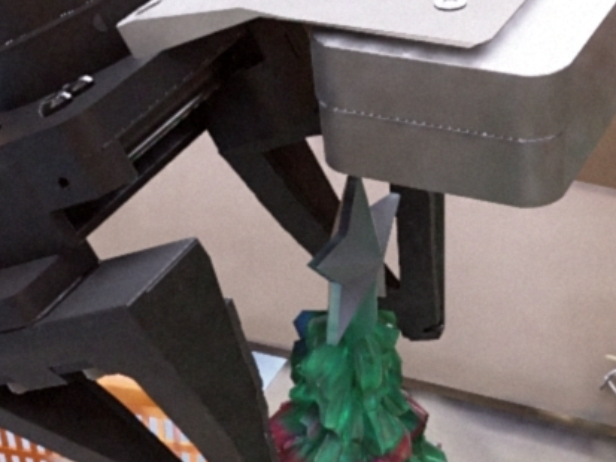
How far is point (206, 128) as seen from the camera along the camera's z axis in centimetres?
24.2

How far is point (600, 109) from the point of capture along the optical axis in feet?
0.661

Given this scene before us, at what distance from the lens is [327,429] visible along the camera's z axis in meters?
0.273

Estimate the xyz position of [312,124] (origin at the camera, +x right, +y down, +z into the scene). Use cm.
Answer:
(0.1, -2.4, 29.3)

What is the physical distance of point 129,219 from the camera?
0.574 m

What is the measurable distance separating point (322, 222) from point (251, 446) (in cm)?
9.0

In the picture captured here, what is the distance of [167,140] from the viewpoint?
241 mm

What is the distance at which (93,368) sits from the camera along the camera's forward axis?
0.215 metres

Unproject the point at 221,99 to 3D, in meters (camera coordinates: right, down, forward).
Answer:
(-0.016, -0.024, 0.237)

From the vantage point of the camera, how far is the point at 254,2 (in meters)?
0.198

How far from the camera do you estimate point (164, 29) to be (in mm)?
209

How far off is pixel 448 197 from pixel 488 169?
0.399 m

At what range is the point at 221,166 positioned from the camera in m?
0.612

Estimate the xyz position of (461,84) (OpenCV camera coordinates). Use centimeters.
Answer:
(2.2, -2.1, 18.4)
